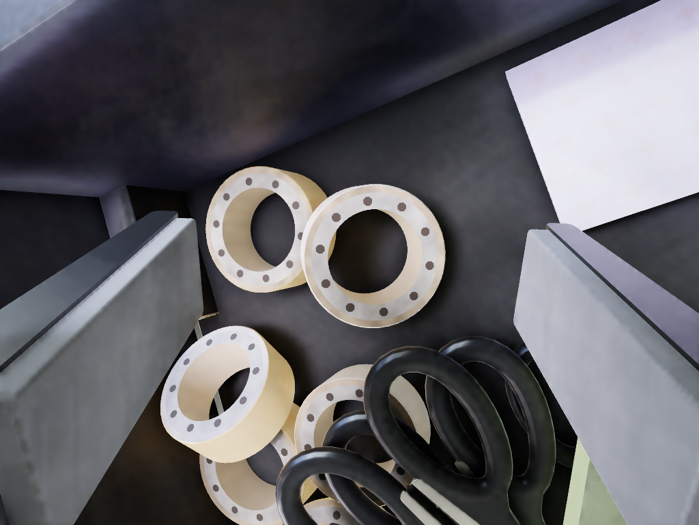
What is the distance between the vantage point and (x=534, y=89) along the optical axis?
14.4 cm

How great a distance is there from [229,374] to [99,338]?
5.46 inches

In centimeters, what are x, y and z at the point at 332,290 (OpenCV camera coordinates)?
(-0.5, 0.8, 14.5)

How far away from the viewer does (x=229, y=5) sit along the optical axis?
9.2cm

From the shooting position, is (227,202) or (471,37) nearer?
(471,37)

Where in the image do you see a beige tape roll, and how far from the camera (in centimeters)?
[406, 210], 14.5 centimeters

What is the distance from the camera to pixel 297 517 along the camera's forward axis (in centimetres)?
14.2

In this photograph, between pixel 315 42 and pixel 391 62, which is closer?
pixel 315 42

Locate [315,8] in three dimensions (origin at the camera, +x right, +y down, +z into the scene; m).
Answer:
(-0.007, -0.050, 0.101)

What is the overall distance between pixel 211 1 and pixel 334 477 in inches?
4.89

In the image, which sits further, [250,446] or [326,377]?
[326,377]

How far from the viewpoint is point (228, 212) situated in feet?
0.57

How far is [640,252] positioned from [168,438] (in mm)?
158

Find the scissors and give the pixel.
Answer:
(521, 490)

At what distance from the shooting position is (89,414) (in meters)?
0.05

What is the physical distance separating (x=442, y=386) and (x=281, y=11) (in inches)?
4.00

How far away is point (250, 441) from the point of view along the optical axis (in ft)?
0.52

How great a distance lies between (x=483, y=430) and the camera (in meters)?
0.14

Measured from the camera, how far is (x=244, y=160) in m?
0.18
